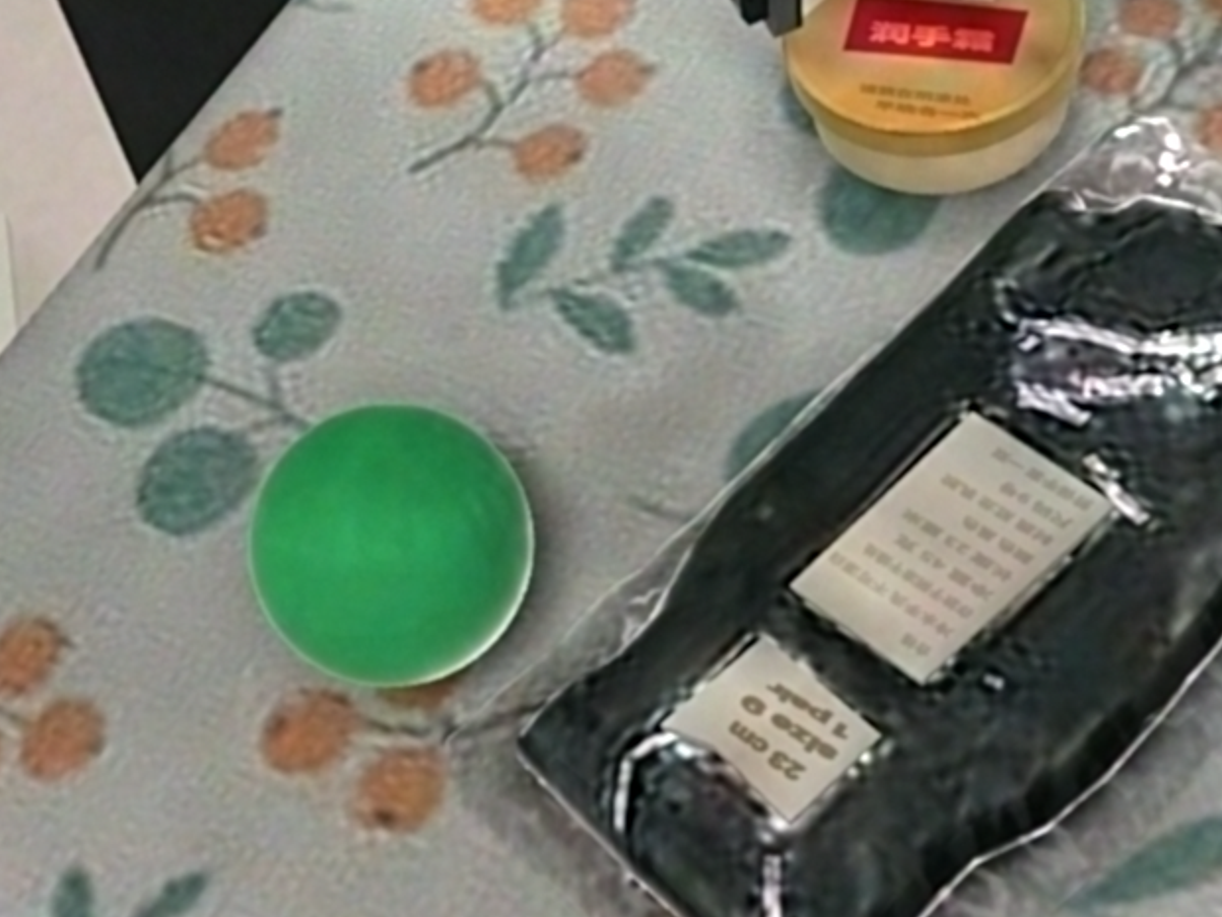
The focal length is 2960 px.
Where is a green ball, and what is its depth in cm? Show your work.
Position in the image: (424, 529)
Endpoints: (248, 544), (532, 544)
Span in the image = 532 - 248 = 284 px
True span ≈ 6.1 cm
Depth = focal length × true span / span in the image = 2960 × 6.1 / 284 = 63.6 cm
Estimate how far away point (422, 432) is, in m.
0.63
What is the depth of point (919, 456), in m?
0.66
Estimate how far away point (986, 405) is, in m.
0.66
